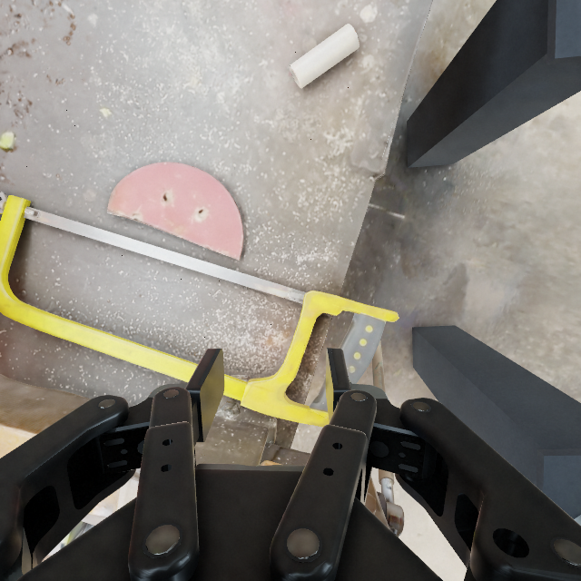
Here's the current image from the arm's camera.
Test item: indicate whether the pink half disc seen at (x=193, y=196) is located left or right of the gripper.
(1) left (2) right
Answer:
(1) left
Verify: TCP axis passes within 20 millimeters of the point at (x=335, y=291).
(1) Yes (2) No
Answer:
(2) No
Relative to my gripper, is the yellow hacksaw seen at (x=367, y=333) on the left or the right?
(1) right (2) left
Answer:
(1) right
